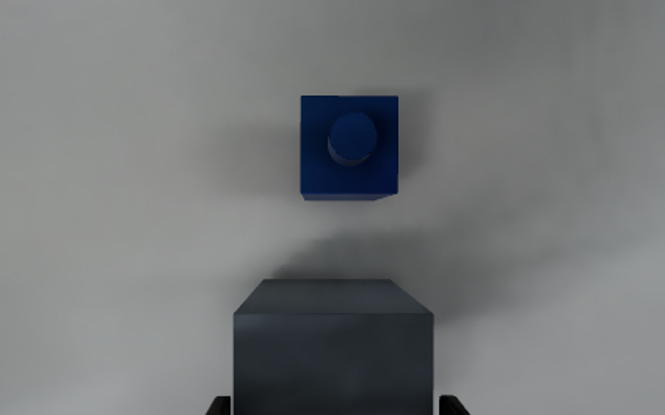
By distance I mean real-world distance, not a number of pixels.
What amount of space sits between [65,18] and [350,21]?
0.180 m

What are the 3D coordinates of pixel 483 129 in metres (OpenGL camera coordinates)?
(0.095, 0.049, -0.252)

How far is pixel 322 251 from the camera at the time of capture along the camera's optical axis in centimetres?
24.4

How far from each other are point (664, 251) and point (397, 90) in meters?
0.198

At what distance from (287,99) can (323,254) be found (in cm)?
10.1

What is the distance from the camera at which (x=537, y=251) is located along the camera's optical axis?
9.87 inches

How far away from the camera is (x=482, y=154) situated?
0.251 meters

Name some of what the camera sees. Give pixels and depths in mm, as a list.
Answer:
- blue block (350, 135): 158 mm

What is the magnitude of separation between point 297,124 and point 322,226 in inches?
2.62

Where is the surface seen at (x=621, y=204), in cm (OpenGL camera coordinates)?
(18.3, 0.2, -25.4)

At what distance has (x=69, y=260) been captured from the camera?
0.236 meters

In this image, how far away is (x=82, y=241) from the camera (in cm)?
23.7

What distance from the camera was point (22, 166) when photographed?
0.777ft

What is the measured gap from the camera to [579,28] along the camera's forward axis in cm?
25.7

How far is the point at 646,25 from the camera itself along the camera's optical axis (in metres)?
0.259

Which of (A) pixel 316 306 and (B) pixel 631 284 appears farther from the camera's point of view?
(B) pixel 631 284

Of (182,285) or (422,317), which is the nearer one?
(422,317)
